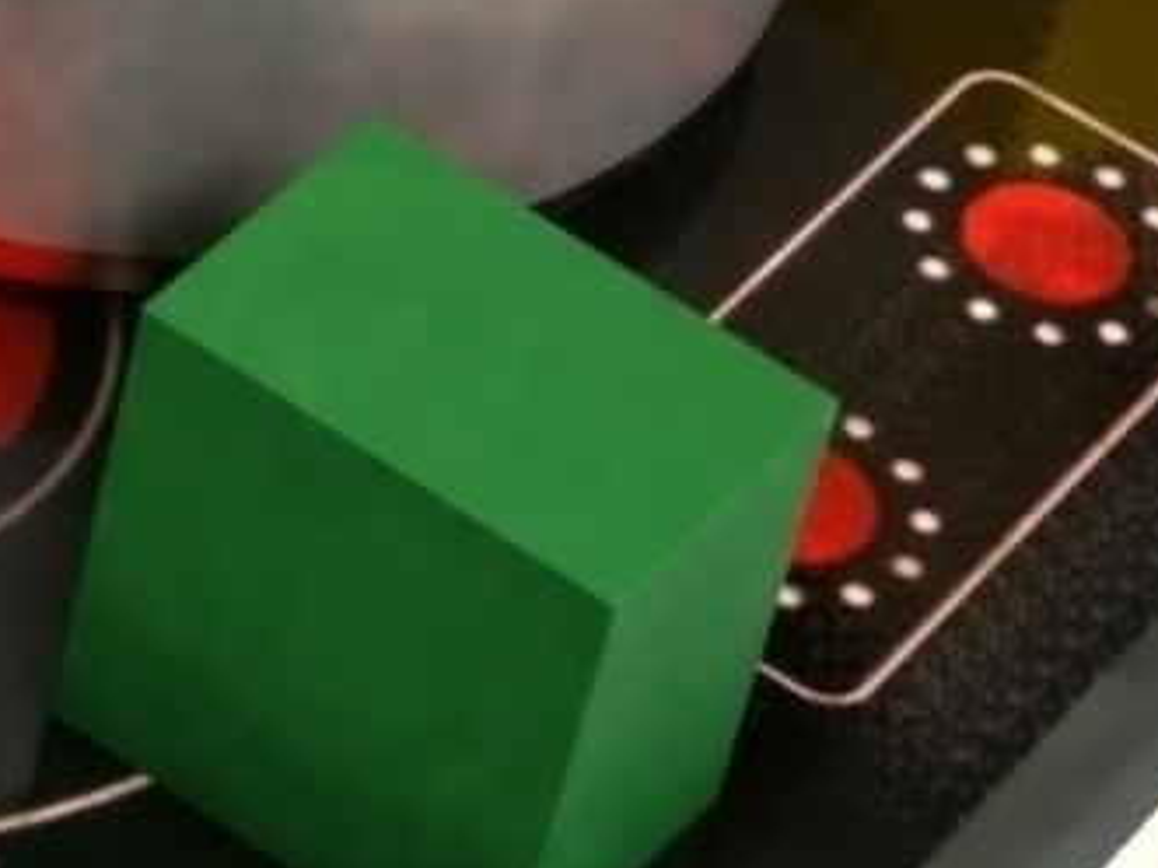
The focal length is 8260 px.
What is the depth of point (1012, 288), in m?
0.603
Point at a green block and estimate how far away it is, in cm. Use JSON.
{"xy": [477, 589], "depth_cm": 52.2}
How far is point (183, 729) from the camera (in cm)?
54.6
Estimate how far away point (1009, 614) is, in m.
0.578
